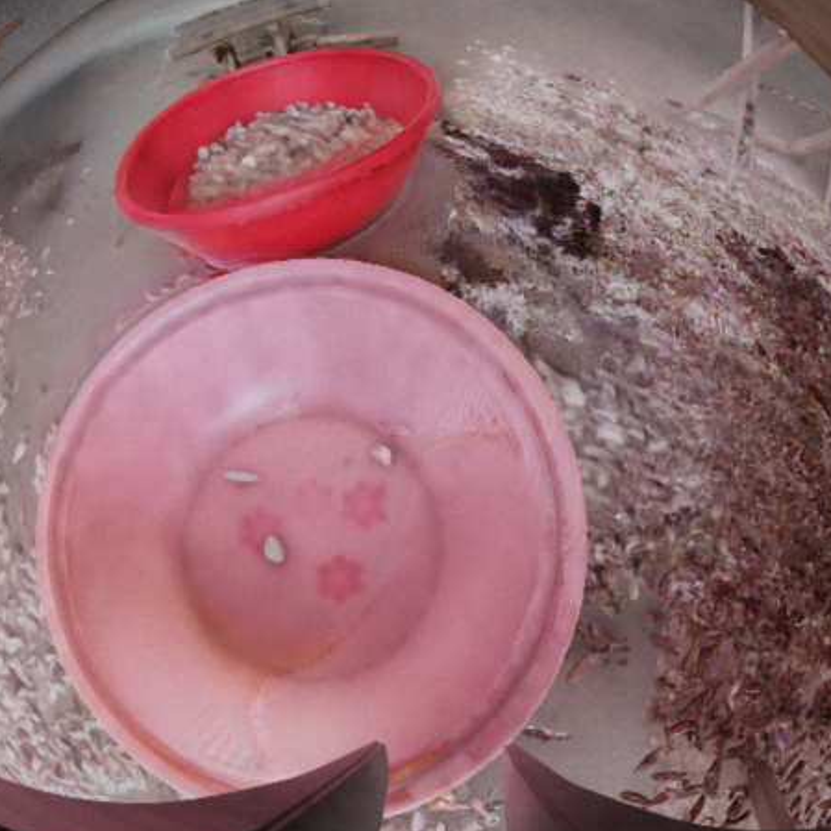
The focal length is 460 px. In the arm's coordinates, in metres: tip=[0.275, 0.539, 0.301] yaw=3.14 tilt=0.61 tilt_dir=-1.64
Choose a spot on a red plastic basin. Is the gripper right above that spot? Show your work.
Red plastic basin: pixel (326, 206)
Spot straight below the gripper: (443, 650)
Error right in the picture ≈ -0.106 m
Error up in the picture ≈ 0.344 m
Picture right, in the arm's axes = (cos(yaw), sin(yaw)) = (cos(3.14), sin(3.14)) = (-1.000, 0.002)
Picture up, in the arm's axes = (-sin(yaw), cos(yaw)) = (-0.002, -1.000)
Move = error right × picture right + error up × picture up = -0.106 × (-1.000, 0.002) + 0.344 × (-0.002, -1.000) = (0.105, -0.344) m
Target = tip + move = (0.275, 0.539) + (0.105, -0.344) = (0.380, 0.195) m
Distance to move = √(0.105² + (-0.344)²) = 0.360 m
Lined up (within 0.02 m)? 0.360 ≥ 0.02, so no
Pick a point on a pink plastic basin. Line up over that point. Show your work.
Pink plastic basin: pixel (269, 378)
Spot straight below the gripper: (443, 650)
Error right in the picture ≈ -0.149 m
Error up in the picture ≈ 0.208 m
Picture right, in the arm's axes = (cos(yaw), sin(yaw)) = (cos(3.14), sin(3.14)) = (-1.000, 0.002)
Picture up, in the arm's axes = (-sin(yaw), cos(yaw)) = (-0.002, -1.000)
Move = error right × picture right + error up × picture up = -0.149 × (-1.000, 0.002) + 0.208 × (-0.002, -1.000) = (0.149, -0.208) m
Target = tip + move = (0.275, 0.539) + (0.149, -0.208) = (0.424, 0.331) m
Distance to move = √(0.149² + (-0.208)²) = 0.256 m
Already lined up (within 0.02 m)? 0.256 ≥ 0.02, so no
